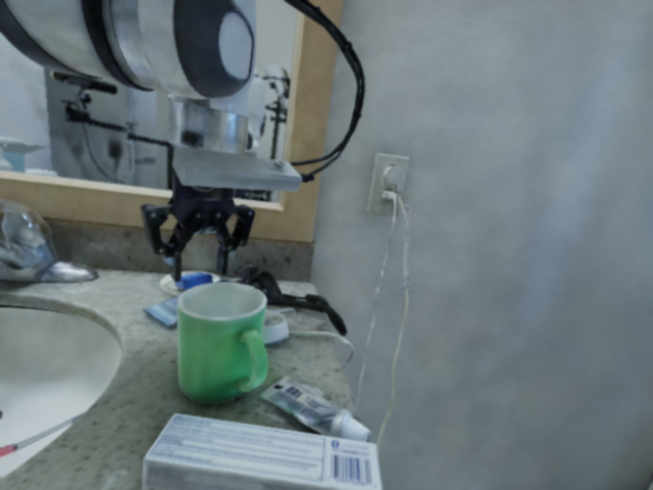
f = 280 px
Along the viewing direction, how far away is the spot at pixel (35, 13)?
Answer:
The spot at pixel (35, 13) lies at roughly 19.9 cm from the camera.
Give an estimate of the distance between the toothbrush at (22, 444) and the white cable at (387, 195).
Answer:
A string stretched from the toothbrush at (22, 444) to the white cable at (387, 195) would measure 56.3 cm.
The small white tube at (284, 395) vs the white cable at (387, 195): is the first one farther from the camera?
Answer:
no
